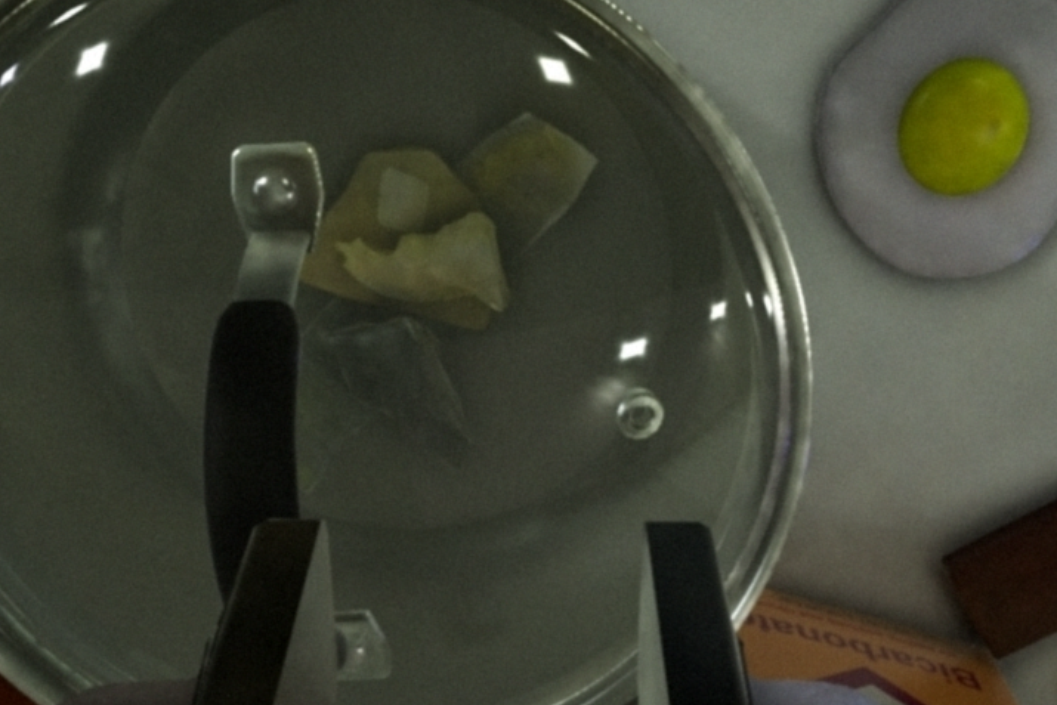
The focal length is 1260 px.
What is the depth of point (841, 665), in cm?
32.3
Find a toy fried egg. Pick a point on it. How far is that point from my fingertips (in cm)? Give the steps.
Where the fingertips would meet: at (485, 607), depth ≈ 13.7 cm
Toy fried egg: at (1008, 83), depth ≈ 28.8 cm
Ahead = object depth − fingertip depth = 28.8 − 13.7 = 15.1 cm
Right of the fingertips ≈ 11.2 cm
Down from the fingertips ≈ -10.5 cm
Straight-line distance = √(ahead² + right² + down²) = √(15.1² + 11.2² + (-10.5)²) = 21.5 cm
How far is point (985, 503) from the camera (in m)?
0.342
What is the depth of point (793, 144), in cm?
30.4
